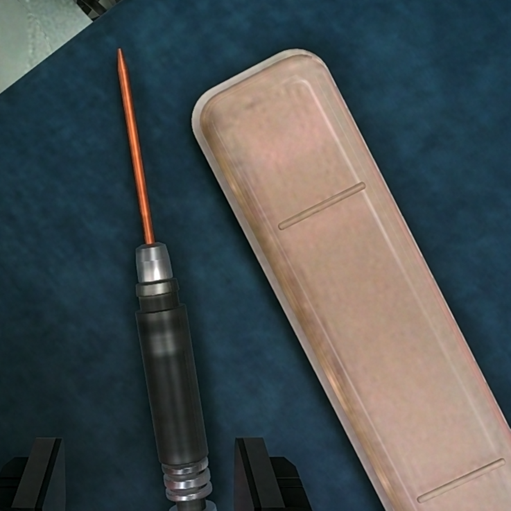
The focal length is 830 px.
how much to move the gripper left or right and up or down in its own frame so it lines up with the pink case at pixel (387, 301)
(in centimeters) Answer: In the end effector's frame, pointing the fingers straight at the pink case at pixel (387, 301) calls for a shift of 7.4 cm to the right and 3.0 cm up.
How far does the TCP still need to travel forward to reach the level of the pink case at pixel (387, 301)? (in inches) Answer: 2.3 in or so.
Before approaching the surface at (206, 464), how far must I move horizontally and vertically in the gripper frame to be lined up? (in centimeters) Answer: To center the surface at (206, 464) on the tool axis, the gripper moves 1.9 cm to the right and 3.0 cm down.
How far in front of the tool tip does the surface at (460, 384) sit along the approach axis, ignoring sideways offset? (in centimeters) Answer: Close to 5.3 cm.
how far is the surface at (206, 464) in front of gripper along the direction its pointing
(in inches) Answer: Around 2.6 in to go.
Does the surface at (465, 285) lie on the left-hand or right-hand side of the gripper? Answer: Should be right.
